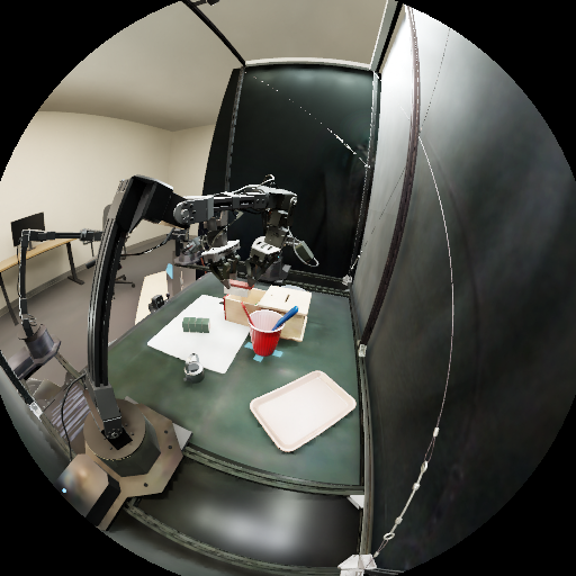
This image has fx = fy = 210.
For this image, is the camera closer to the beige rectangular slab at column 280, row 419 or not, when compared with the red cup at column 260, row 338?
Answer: Yes
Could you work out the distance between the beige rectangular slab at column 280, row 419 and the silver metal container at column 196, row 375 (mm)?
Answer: 220 mm
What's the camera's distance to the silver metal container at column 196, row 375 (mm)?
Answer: 440 mm
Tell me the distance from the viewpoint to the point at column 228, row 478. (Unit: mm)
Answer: 259 mm
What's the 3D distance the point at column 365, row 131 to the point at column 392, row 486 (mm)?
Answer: 1342 mm
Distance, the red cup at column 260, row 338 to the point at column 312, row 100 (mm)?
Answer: 1192 mm
